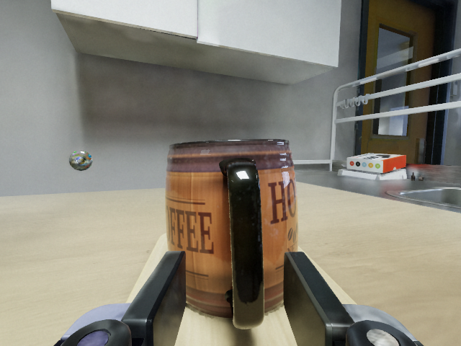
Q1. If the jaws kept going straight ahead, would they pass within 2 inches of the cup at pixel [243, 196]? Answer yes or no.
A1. yes

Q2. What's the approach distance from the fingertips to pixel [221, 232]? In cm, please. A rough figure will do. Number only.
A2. 4

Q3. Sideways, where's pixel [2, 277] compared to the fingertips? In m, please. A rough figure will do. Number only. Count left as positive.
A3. 0.20

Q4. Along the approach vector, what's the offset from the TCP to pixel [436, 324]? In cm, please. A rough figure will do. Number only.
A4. 6

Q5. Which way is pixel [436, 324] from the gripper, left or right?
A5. right

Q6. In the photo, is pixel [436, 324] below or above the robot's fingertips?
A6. below

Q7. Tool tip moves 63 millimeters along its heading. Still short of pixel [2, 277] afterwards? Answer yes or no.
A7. yes

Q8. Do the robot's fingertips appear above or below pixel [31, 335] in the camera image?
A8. above

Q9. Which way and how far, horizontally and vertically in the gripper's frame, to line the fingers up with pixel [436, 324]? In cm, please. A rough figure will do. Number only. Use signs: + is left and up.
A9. -13, -6

